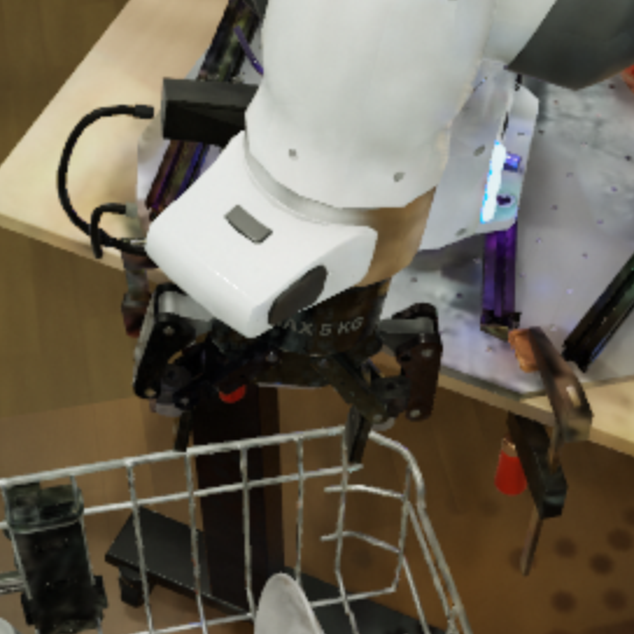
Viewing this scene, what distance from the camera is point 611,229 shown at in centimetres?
119.1

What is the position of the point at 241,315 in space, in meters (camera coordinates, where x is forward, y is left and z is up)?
(0.575, 0.030, 0.000)

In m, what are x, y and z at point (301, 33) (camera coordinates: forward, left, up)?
(0.537, 0.006, 0.106)

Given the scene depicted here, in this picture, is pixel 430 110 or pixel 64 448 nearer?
pixel 430 110

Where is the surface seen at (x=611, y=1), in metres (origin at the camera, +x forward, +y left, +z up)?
(0.596, -0.121, 0.130)

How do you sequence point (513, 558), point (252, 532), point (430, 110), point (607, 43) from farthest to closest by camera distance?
point (513, 558) > point (252, 532) > point (607, 43) > point (430, 110)

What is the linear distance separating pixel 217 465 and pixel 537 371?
458mm

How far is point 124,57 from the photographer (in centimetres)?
133.5

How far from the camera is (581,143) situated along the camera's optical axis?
1.255 meters

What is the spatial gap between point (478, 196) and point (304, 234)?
0.549 meters

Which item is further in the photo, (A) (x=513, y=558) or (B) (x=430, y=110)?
(A) (x=513, y=558)

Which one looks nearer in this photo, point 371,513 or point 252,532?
point 252,532

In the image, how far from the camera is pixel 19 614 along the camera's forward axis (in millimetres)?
1770

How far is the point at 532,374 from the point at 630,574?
0.807 m

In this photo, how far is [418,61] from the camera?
0.532 metres

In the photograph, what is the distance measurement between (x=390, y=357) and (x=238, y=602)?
64.6 centimetres

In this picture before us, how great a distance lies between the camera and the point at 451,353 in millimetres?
1108

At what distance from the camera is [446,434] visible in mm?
1948

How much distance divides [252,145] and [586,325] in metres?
0.555

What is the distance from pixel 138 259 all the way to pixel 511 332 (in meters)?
0.299

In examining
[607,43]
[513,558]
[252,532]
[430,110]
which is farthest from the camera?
[513,558]

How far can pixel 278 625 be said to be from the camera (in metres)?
1.032

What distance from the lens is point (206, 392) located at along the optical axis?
2.346 ft
